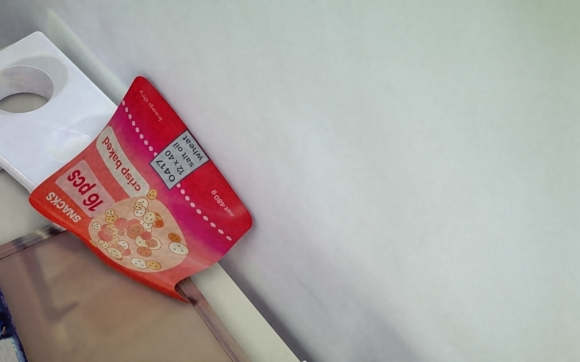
How far does the camera sit from the red food pouch located at (170, 201), in inches? Answer in a sentence.

The camera is 43.2 inches from the red food pouch located at (170, 201).

depth from camera for the spot at pixel (167, 102)
I need it in inches. Answer in a sentence.

It's 45.0 inches away.

Could you check which is nearer to the camera, the spot at pixel (131, 68) or the spot at pixel (525, 173)? Tell me briefly.

Should be the spot at pixel (525, 173).

Estimate the real-world distance between the red food pouch located at (170, 201) and the spot at pixel (195, 191). I need it in inches. Tell me briefly.

roughly 1.3 inches

I want to know how far the spot at pixel (195, 191) is from the camera. I need it in inches. Tell me briefly.

Approximately 43.1 inches.

Tell me how far into the scene the spot at pixel (384, 345) sits, measured from the camera. I need it in inches. Tell me briefly.

37.4 inches, roughly.

Find the distance between the spot at pixel (362, 56) and the camera. I need it in inches. Answer in a sentence.

It's roughly 30.0 inches from the lens.

